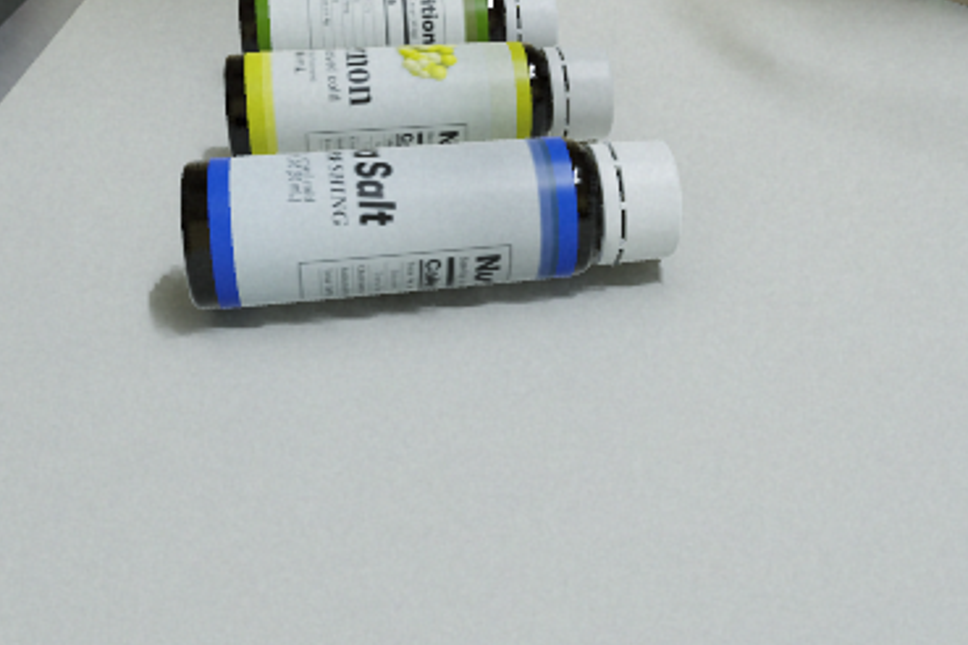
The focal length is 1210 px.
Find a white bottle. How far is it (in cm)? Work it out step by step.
Position in the image: (539, 229)
Edges: (181, 235), (603, 207)
Size in pixels = √((603 - 181)² + (235 - 207)²) = 423 px
Actual size ≈ 6.4 cm
Depth = focal length × actual size / size in pixels = 1210 × 6.4 / 423 = 18.3 cm
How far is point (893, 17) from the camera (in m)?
0.385
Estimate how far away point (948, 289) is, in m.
0.206
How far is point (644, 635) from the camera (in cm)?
12.8
